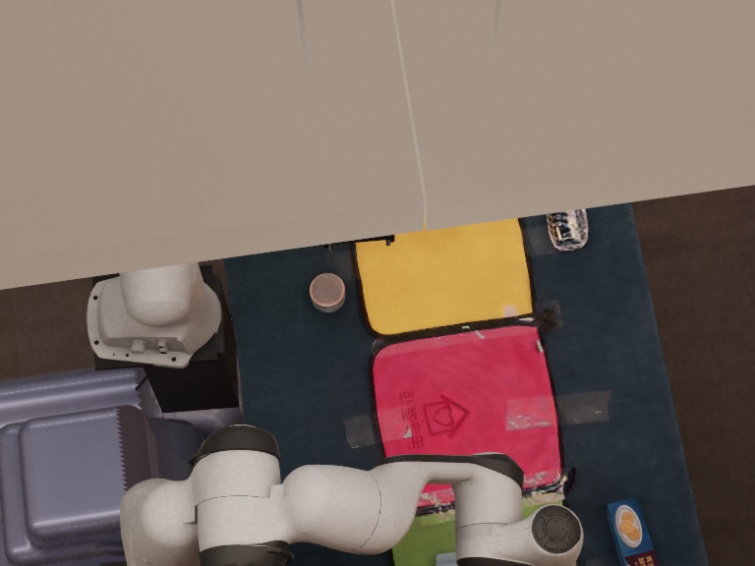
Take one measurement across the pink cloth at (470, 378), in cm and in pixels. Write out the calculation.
Real size ≈ 41.0 cm
Edge pixels: (375, 351), (609, 419)
Apparent size = √((609 − 375)² + (419 − 351)²) = 244 px
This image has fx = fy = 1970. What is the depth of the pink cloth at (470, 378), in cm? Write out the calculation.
Distance = focal length × real size / apparent size = 1970 × 41.0 / 244 = 331.0 cm
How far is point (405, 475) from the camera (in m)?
2.649
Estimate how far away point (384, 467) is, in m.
2.656
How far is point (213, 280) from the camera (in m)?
3.362
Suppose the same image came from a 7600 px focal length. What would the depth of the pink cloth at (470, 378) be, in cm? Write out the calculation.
Distance = focal length × real size / apparent size = 7600 × 41.0 / 244 = 1277.0 cm
